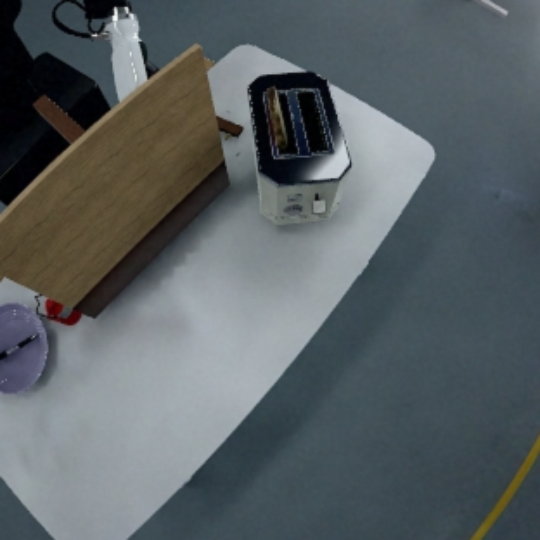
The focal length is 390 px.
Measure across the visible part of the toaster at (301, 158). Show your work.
Actual span: about 28.9 cm
Opposite edges: (291, 72), (310, 223)
Apparent span = sqrt((310 - 291)^2 + (223 - 72)^2) = 152 px
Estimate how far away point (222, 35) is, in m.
2.017
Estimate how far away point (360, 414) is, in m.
1.242
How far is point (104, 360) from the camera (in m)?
0.709
